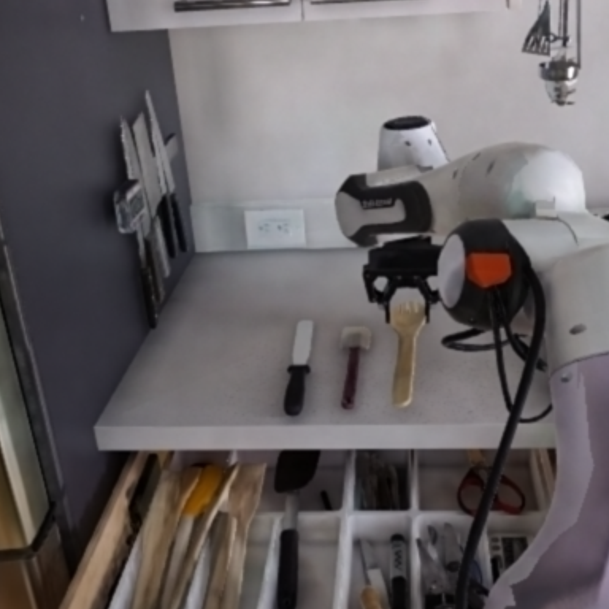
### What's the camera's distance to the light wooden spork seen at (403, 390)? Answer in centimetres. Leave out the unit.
121

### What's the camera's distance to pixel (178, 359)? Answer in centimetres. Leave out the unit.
142

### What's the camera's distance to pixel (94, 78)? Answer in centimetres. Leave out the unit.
127

